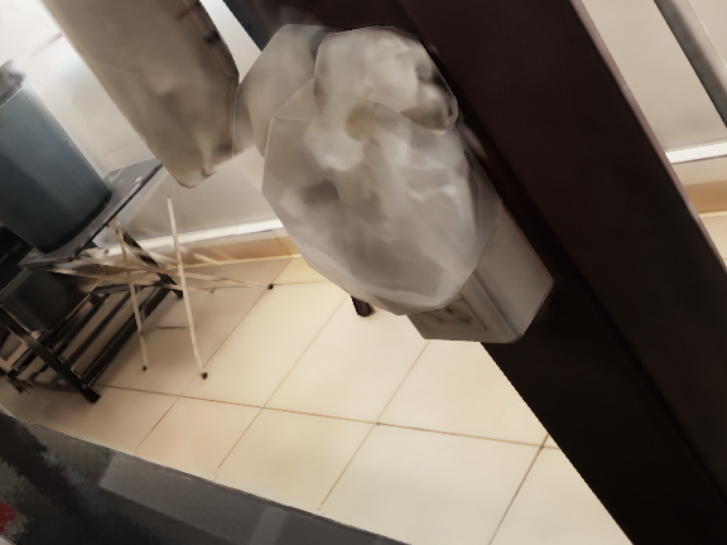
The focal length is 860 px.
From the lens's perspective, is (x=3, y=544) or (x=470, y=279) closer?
(x=470, y=279)

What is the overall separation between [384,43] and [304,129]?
0.155 feet

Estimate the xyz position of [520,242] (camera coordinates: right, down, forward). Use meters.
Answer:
(0.075, -0.014, 0.409)

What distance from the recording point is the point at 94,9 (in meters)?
0.39

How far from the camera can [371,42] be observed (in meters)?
0.35

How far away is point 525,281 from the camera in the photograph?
410 mm

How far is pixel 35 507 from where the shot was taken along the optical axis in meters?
1.52

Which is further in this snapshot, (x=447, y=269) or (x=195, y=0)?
(x=195, y=0)

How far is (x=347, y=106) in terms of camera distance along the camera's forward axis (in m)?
0.34

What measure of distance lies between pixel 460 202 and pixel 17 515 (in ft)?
4.72

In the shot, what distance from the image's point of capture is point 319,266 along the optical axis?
1.427ft

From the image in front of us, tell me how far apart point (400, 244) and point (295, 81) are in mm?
86

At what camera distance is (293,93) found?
0.37m

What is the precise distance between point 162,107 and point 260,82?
5.9cm

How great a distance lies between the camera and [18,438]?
1835mm

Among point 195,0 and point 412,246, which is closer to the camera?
point 412,246

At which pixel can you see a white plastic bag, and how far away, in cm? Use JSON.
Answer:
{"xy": [321, 146], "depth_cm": 34.7}

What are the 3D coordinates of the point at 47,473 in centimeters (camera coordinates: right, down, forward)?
(-58.7, 37.4, 160.6)
